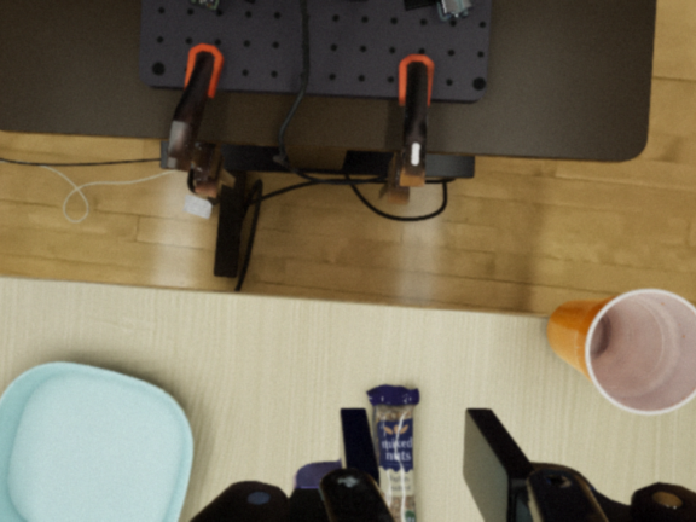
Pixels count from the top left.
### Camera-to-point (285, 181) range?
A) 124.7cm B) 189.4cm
A)

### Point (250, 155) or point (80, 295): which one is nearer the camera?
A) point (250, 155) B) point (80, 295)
B)

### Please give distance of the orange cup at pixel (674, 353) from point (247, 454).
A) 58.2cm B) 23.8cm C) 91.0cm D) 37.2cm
D)

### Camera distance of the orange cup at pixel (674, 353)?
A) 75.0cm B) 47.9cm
B)

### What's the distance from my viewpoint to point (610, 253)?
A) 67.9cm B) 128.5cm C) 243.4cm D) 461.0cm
B)

